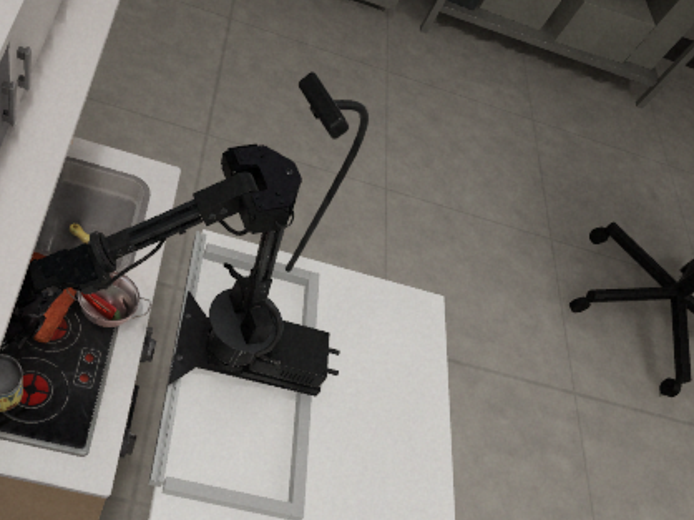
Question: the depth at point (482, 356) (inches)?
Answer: 80 inches

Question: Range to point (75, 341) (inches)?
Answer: 37 inches

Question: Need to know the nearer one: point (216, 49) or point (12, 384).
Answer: Point (12, 384)

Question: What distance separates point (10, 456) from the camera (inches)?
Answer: 32 inches

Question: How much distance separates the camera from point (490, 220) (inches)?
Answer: 95 inches

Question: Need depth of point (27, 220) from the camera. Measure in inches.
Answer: 28 inches

